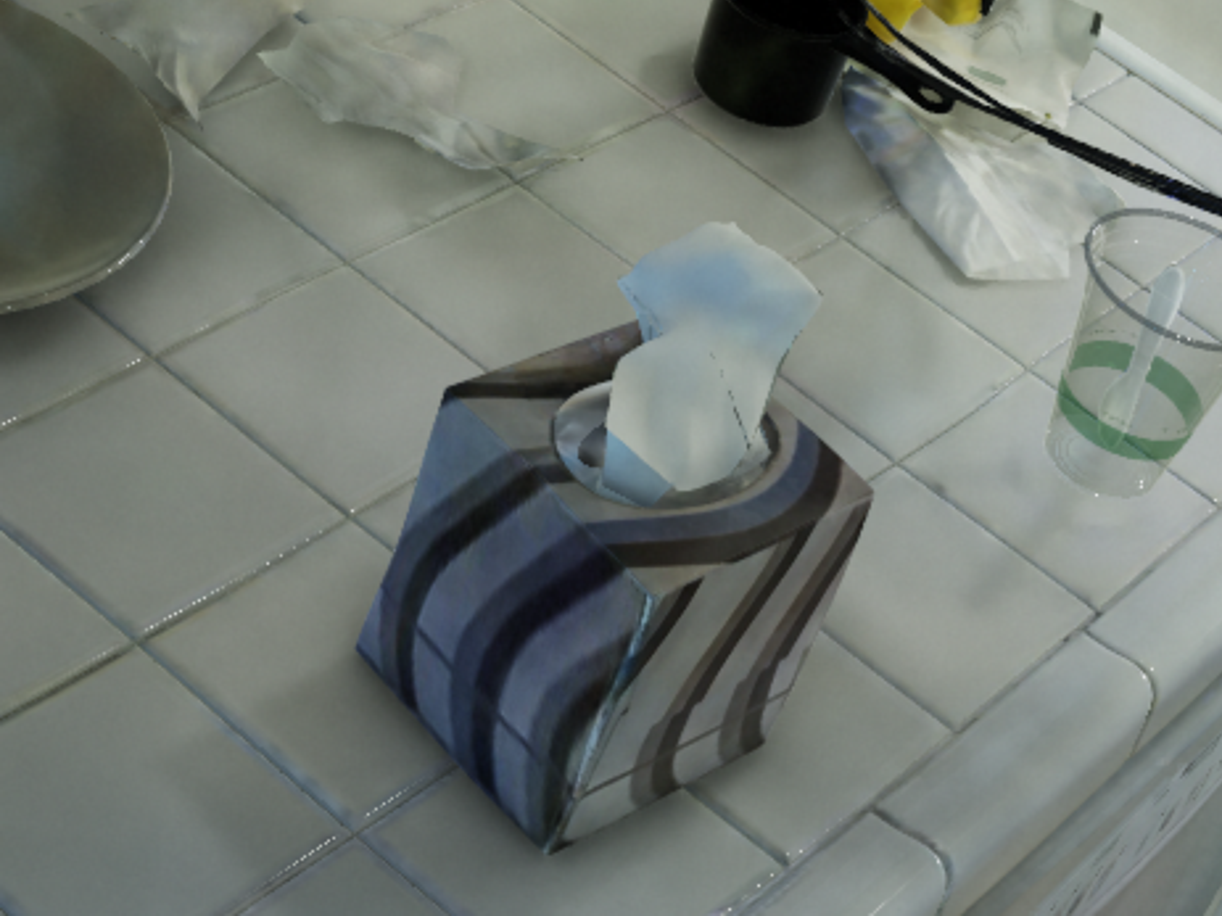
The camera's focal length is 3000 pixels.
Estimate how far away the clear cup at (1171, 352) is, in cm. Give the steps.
Actual size ≈ 12.5 cm
Edge pixels: (1141, 498), (1198, 221)
Size in pixels = √((1198 - 1141)² + (498 - 221)²) = 283 px
Distance from the camera = focal length × actual size / size in pixels = 3000 × 12.5 / 283 = 132.5 cm
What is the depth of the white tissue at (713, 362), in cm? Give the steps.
Actual size ≈ 9.7 cm
Edge pixels: (704, 485), (725, 224)
Size in pixels = √((725 - 704)² + (485 - 224)²) = 262 px
Distance from the camera = focal length × actual size / size in pixels = 3000 × 9.7 / 262 = 111.1 cm
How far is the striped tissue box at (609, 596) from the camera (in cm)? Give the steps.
Actual size ≈ 15.8 cm
Edge pixels: (414, 493), (791, 693)
Size in pixels = √((791 - 414)² + (693 - 493)²) = 427 px
Distance from the camera = focal length × actual size / size in pixels = 3000 × 15.8 / 427 = 111.0 cm
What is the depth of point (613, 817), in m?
1.072
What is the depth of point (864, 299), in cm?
139.1
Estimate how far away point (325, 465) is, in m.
1.176
